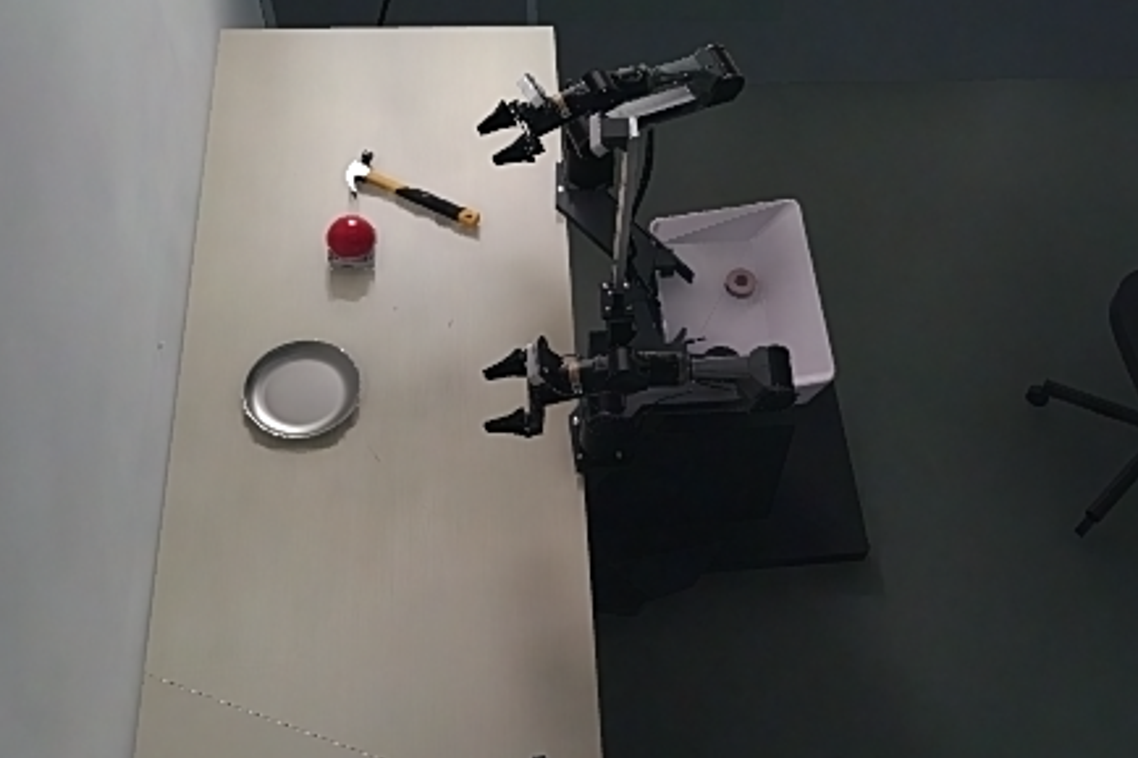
depth of the silver metal plate (m): 2.37
the silver metal plate physical width (m): 0.20
